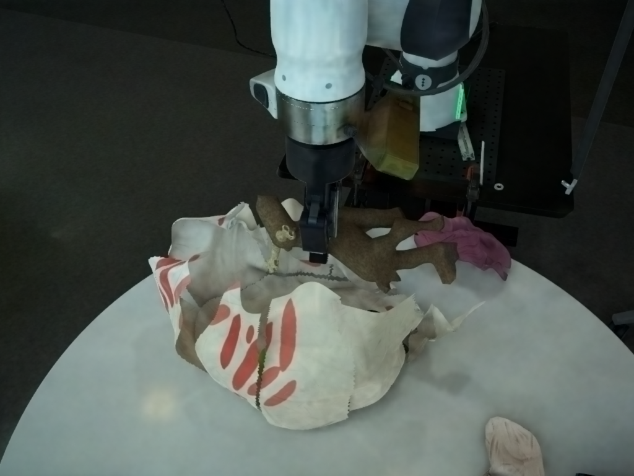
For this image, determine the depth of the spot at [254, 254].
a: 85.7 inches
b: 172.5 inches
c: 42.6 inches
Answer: c
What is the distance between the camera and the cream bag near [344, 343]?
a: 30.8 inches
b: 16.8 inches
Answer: a
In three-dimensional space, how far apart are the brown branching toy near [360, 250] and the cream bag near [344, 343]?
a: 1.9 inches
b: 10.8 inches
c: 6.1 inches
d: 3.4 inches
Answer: c
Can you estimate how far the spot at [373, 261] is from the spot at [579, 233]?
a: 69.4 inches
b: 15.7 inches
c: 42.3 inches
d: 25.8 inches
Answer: a
